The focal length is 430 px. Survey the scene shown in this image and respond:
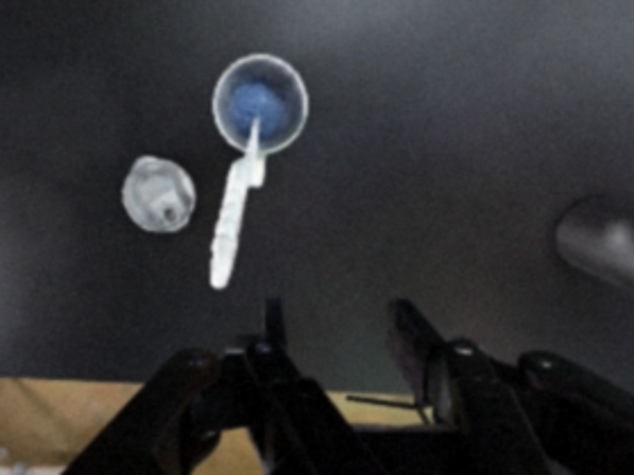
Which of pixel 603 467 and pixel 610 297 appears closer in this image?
pixel 603 467

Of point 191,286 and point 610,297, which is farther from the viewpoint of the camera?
point 610,297

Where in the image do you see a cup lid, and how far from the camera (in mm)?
(152, 206), 501 mm

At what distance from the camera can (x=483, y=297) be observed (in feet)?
2.03

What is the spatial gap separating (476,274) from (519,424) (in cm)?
54.0

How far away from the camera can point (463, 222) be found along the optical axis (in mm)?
582

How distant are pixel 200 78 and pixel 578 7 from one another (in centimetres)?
42.8

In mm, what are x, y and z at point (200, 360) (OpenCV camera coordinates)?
(-33, 33, 109)

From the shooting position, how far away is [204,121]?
49.3cm

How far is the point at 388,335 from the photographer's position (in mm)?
171

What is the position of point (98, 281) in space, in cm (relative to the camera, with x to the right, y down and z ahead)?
(-29.8, 6.0, 52.6)

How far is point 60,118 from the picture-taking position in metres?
0.46

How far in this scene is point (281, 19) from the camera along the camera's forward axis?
1.564 ft

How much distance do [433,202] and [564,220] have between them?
16.4 cm

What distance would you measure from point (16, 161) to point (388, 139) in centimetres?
45.2

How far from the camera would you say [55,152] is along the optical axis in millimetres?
473

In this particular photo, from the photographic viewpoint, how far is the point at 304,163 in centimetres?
52.7

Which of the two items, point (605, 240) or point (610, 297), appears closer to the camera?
point (605, 240)

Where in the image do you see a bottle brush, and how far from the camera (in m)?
(268, 102), 0.411 m
